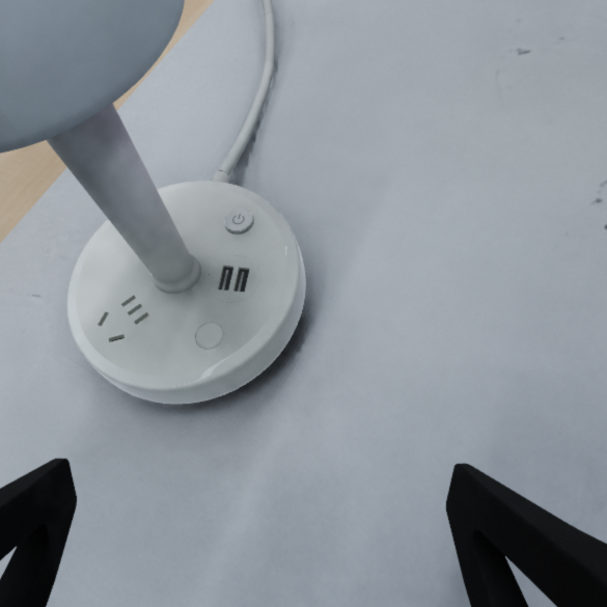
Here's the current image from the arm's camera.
Give me the direct distance from the spot at pixel (259, 81) to the white lamp power cord at (258, 102).
A. 1.5 centimeters
B. 0.7 centimeters
C. 0.4 centimeters
D. 2.9 centimeters
D. 2.9 centimeters
Which of the two, the white lamp power cord at (258, 102) or the spot at pixel (203, 568), is further from the camera?
A. the white lamp power cord at (258, 102)
B. the spot at pixel (203, 568)
A. the white lamp power cord at (258, 102)
Work out how far the spot at pixel (406, 437) is from the camera's viewpoint.
A. 12.5 centimeters
B. 7.4 centimeters
C. 21.3 centimeters
C. 21.3 centimeters
Tell me how far into the scene the spot at pixel (395, 296) sits, measured from the camera.
A. 24.7 centimeters
B. 16.3 centimeters
A. 24.7 centimeters
Which is closer to the camera if you compare the spot at pixel (99, 190) and the spot at pixel (507, 89)?
A. the spot at pixel (507, 89)
B. the spot at pixel (99, 190)
B. the spot at pixel (99, 190)
farther from camera: the spot at pixel (259, 81) or the spot at pixel (270, 309)?
A. the spot at pixel (270, 309)
B. the spot at pixel (259, 81)
B. the spot at pixel (259, 81)
Not the pixel distance, the real one: how far is the spot at pixel (406, 437) from the spot at pixel (507, 89)?
A. 40.3 centimeters
B. 21.8 centimeters
B. 21.8 centimeters
